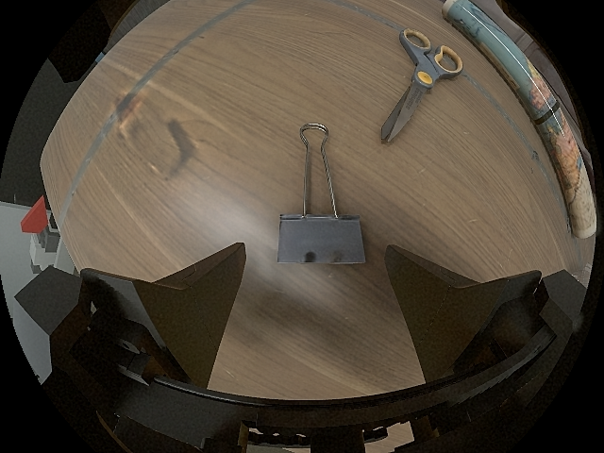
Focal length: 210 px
how far is it the binder clip at (x=314, y=248) to the scissors at (x=421, y=84) -> ~178 millimeters
how far is it the point at (x=496, y=219) to the point at (x=266, y=271) -> ~218 millimeters
how far is it the point at (x=341, y=355) to the point at (x=114, y=183) -> ~251 millimeters
how far is it the point at (x=371, y=372) to the point at (x=445, y=92) -> ~275 millimeters
the camera and the binder clip at (x=314, y=248) more than 51 millimeters apart? -> yes
At what distance from the camera does the scissors at (x=421, y=84) appear? -> ~141 millimeters
